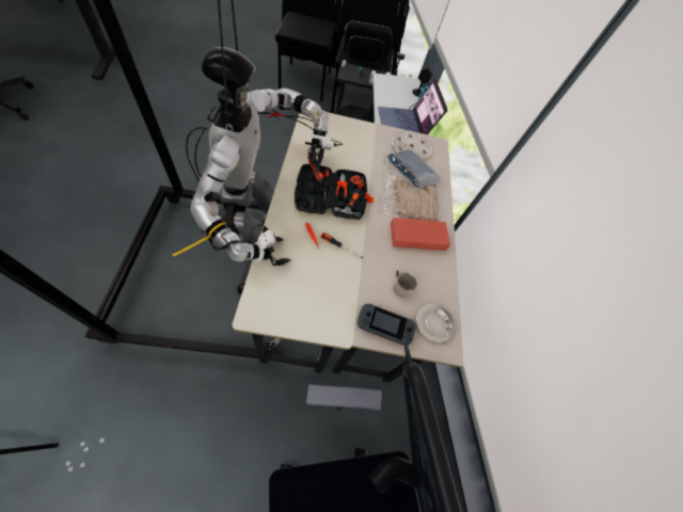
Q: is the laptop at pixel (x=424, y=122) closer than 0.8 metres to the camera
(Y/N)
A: N
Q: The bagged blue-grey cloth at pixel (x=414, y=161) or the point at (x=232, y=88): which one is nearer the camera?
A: the point at (x=232, y=88)
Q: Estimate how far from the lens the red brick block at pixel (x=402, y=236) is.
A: ~1.24 metres
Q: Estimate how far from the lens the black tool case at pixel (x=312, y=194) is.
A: ~1.33 metres
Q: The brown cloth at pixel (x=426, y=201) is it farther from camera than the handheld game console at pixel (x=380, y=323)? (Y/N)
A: Y
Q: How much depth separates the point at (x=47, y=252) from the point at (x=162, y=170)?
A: ~0.42 metres
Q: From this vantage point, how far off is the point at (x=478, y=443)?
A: ~1.62 metres
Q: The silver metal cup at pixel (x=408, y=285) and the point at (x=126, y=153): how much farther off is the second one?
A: ~1.10 metres
